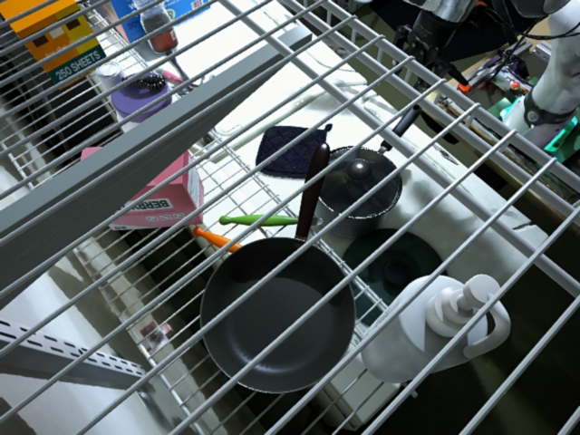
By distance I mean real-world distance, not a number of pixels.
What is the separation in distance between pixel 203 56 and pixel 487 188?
0.904 metres

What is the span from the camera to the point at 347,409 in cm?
71.6

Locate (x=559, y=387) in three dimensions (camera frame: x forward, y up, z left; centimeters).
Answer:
(160.6, -68.3, -108.4)

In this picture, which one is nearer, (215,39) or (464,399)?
(215,39)

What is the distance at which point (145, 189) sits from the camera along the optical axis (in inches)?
20.34

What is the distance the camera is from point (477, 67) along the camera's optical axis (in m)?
1.354

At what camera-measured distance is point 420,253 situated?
90.4 centimetres

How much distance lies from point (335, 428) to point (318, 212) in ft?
3.478

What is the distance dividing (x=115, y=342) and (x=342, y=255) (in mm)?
519

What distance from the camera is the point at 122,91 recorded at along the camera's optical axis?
630 millimetres

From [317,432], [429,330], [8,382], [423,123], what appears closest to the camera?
[8,382]

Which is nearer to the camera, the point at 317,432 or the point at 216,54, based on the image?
the point at 216,54

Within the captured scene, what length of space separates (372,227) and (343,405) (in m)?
0.377

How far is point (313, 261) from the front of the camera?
0.577 m

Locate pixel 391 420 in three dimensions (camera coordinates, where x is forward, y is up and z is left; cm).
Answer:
(156.8, -79.5, -39.6)

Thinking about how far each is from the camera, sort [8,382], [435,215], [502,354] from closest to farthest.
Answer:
[8,382]
[435,215]
[502,354]

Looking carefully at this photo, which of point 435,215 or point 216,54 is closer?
point 435,215

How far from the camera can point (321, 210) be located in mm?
890

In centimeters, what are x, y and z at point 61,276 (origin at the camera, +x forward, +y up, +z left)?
(57.0, -8.5, 32.6)

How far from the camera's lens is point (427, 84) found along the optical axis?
809 mm

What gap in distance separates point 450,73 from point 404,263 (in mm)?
678

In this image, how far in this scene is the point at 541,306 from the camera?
1.750 meters

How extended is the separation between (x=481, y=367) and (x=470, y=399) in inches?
5.39
